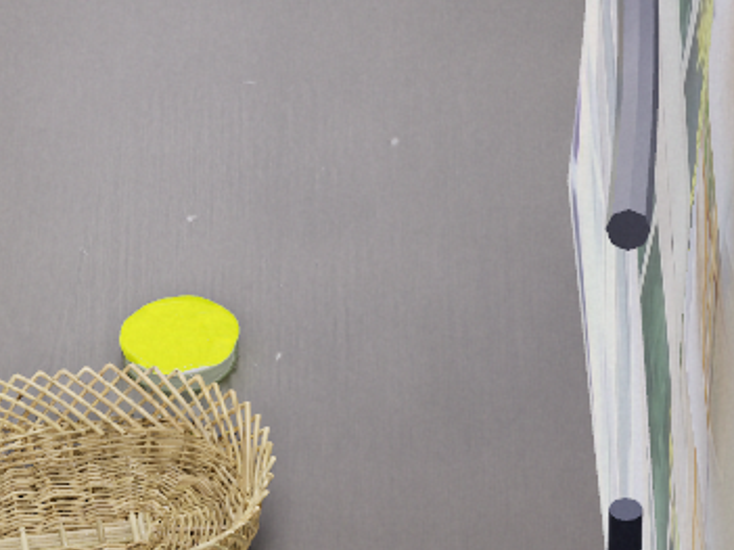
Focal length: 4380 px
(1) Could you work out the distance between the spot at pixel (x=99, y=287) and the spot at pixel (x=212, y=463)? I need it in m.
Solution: ~0.26 m
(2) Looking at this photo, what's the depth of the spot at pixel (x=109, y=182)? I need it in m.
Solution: ~3.48 m
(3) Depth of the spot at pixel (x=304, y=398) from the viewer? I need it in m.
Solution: ~3.27 m
